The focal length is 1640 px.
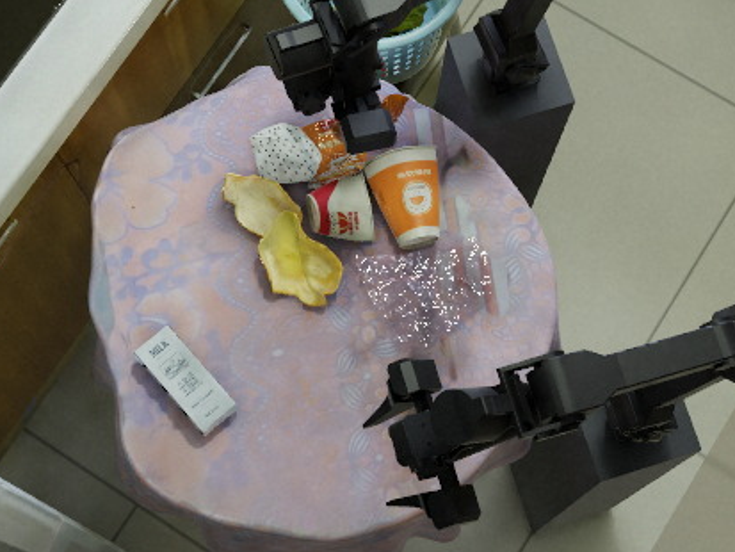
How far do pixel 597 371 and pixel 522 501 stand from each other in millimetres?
1192

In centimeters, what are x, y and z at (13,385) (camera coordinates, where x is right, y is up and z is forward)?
(-55.8, -17.2, 260.4)

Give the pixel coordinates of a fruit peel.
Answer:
(299, 266)

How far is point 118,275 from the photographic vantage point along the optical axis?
216.0cm

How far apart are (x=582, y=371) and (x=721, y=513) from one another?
4.139ft

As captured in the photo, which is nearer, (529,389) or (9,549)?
(529,389)

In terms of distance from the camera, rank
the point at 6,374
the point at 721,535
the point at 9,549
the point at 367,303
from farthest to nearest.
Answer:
the point at 721,535 > the point at 6,374 > the point at 367,303 > the point at 9,549

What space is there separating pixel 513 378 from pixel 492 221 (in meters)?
0.54

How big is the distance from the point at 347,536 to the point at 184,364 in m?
0.30

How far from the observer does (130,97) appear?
7.718 ft

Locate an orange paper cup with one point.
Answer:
[406, 166]

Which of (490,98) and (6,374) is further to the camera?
(6,374)

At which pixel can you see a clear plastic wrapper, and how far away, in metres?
(408, 298), 2.150 metres

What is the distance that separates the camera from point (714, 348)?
67.03 inches

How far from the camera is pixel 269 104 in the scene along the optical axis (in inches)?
87.52

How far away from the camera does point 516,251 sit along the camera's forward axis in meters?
2.18

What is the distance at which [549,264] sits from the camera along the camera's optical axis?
7.146 feet

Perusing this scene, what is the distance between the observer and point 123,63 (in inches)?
88.81

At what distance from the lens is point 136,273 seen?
216.2cm

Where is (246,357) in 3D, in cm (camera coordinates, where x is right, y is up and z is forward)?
(-15.7, -10.5, 213.9)
